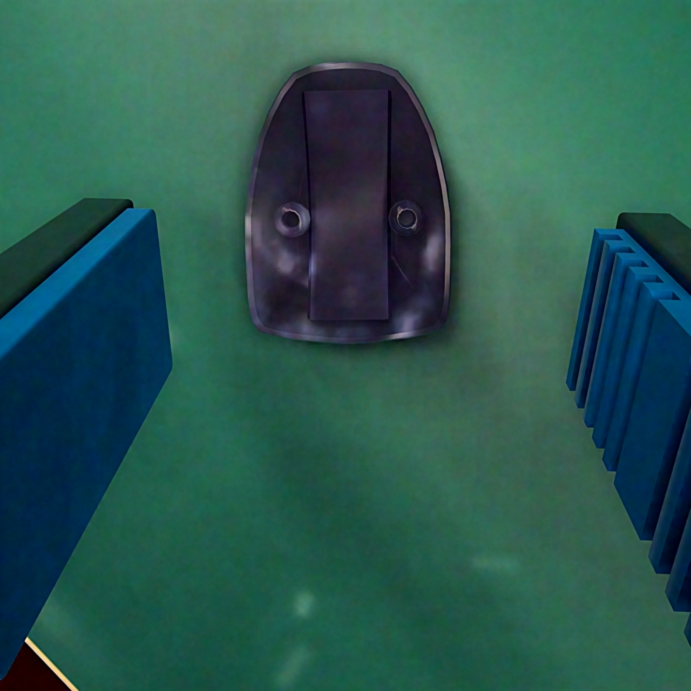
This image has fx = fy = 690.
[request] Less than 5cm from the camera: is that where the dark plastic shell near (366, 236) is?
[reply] no
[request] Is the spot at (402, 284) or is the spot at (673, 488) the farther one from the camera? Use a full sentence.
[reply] Comparing the spot at (402, 284) with the spot at (673, 488), the object at greater depth is the spot at (402, 284).
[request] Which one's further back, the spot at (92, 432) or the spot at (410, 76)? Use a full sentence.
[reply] For the spot at (92, 432) versus the spot at (410, 76), the deeper object is the spot at (410, 76).
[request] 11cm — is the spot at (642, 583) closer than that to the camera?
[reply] no
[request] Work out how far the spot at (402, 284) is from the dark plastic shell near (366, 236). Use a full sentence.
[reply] The actual distance between the spot at (402, 284) and the dark plastic shell near (366, 236) is close to 1.1cm.
